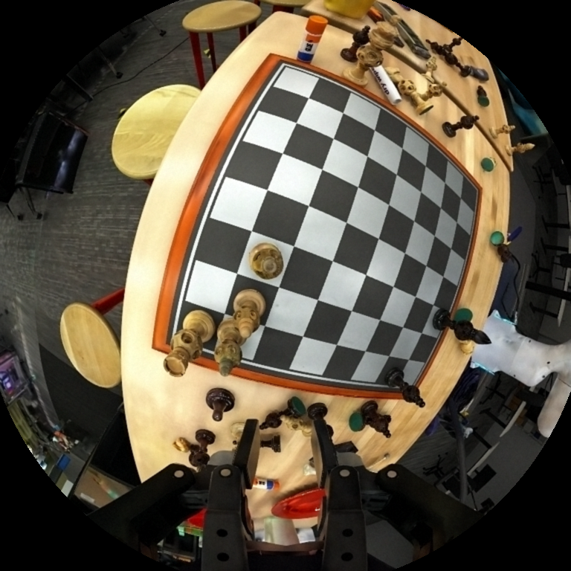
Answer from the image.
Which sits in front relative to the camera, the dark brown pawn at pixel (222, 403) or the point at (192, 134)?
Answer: the point at (192, 134)
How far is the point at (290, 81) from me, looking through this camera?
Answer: 148 millimetres
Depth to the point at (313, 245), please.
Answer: 187 millimetres
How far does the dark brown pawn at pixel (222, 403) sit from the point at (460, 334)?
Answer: 291 millimetres
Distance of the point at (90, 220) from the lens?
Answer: 946 millimetres
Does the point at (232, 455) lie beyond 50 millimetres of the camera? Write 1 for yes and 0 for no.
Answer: 1
